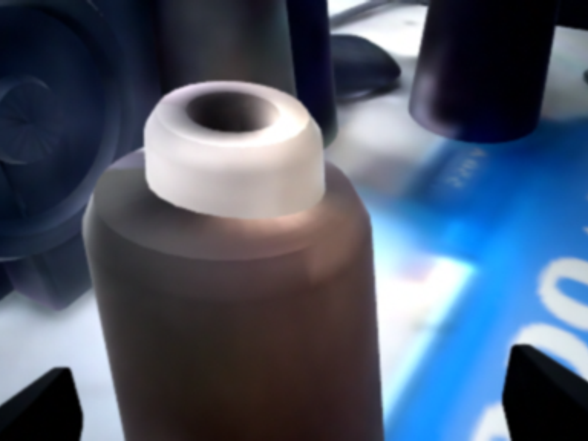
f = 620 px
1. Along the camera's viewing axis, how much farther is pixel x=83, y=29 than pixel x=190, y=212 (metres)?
From the camera, pixel x=83, y=29 is more distant than pixel x=190, y=212 by 0.112 metres.
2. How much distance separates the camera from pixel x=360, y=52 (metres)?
Pixel x=360, y=52 sits 0.364 metres from the camera.
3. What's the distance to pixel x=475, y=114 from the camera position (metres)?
The camera's distance to pixel x=475, y=114 comes out to 0.306 metres.
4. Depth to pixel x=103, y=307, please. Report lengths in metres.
Pixel x=103, y=307 has a depth from the camera of 0.090 metres.
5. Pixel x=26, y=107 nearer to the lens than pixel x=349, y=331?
No
